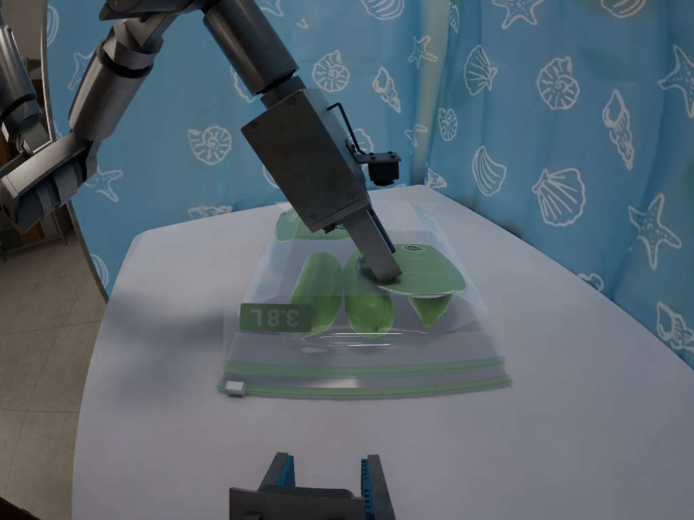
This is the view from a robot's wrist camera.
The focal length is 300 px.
Question: Let me know the depth of the surface at <560, 387>. In centimeters, please.
Answer: 22.4

Question: For the next grasp on the surface at <209, 481>, shift left or shift right?
Answer: left

Question: Tool tip moves 2.4 centimeters along its heading. Still short of the surface at <209, 481> afterwards?
Answer: yes

Question: How far ahead along the tool axis is the surface at <587, 382> from the TCP in centimeters?
Answer: 9.2

Question: Tell me the sideways offset of the surface at <560, 387> relative to the end effector. In centimeters, please. Positive means right.
Answer: +21.6

Question: How much do the fingers need to go left or right to get in line with the surface at <587, 382> in centimeters? Count right as positive.
Answer: +25.4

